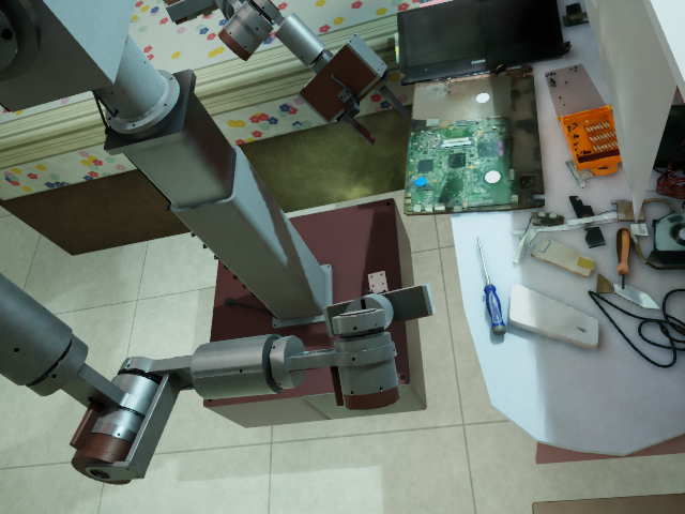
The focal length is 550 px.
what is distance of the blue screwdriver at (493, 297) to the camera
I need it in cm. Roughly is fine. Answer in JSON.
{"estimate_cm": 93}
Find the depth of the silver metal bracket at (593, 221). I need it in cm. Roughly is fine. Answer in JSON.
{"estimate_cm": 96}
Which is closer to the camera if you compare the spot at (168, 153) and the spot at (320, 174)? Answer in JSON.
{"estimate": "spot at (168, 153)"}
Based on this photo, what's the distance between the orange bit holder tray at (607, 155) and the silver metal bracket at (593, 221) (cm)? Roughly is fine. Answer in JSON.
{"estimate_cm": 14}
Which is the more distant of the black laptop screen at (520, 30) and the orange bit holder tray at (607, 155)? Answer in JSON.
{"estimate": "black laptop screen"}
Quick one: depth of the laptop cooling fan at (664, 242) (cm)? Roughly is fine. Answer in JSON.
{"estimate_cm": 90}
